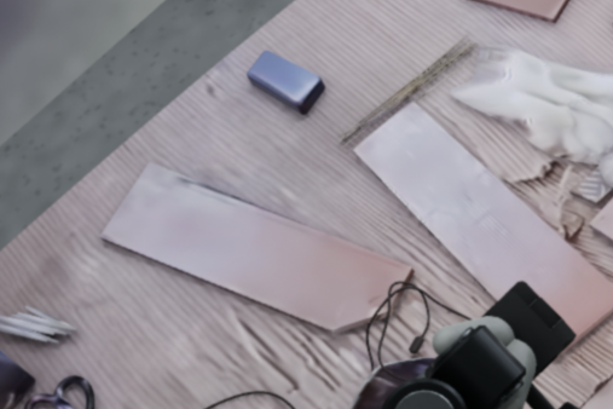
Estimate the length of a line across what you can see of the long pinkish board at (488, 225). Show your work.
Actual span ≈ 11.2 cm
Edge pixels: (455, 258), (517, 198)
Span in the image = √((517 − 455)² + (258 − 198)²) = 86 px
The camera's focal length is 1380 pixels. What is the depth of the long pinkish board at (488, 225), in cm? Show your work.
Distance = focal length × actual span ÷ span in the image = 1380 × 11.2 ÷ 86 = 179.7 cm
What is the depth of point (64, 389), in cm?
178.2
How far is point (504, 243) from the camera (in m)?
1.712
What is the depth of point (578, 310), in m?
1.625
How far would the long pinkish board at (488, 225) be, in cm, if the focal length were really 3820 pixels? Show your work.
Distance = focal length × actual span ÷ span in the image = 3820 × 11.2 ÷ 86 = 497.5 cm
